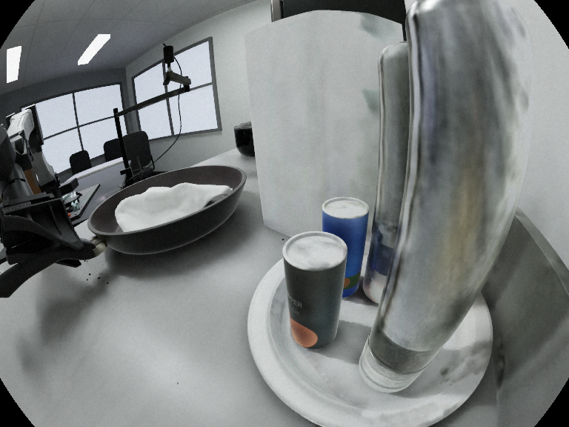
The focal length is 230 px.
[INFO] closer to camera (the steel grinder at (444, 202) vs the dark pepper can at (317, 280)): the steel grinder
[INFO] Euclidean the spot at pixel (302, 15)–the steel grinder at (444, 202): 9.1 in
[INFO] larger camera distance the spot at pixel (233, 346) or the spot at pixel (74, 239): the spot at pixel (74, 239)
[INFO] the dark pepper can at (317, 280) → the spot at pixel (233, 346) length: 4.3 in
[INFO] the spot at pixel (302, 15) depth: 6.7 in
